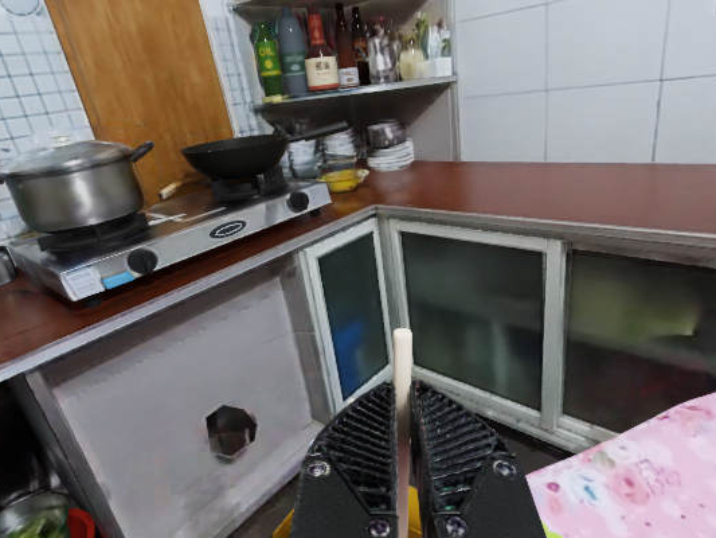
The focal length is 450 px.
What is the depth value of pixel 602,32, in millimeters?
~1294 millimeters
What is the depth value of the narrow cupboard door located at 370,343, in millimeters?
~1489 millimeters
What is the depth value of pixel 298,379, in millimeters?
~1409 millimeters
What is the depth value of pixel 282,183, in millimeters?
~1384 millimeters
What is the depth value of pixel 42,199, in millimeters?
~959 millimeters
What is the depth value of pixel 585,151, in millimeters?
~1445 millimeters
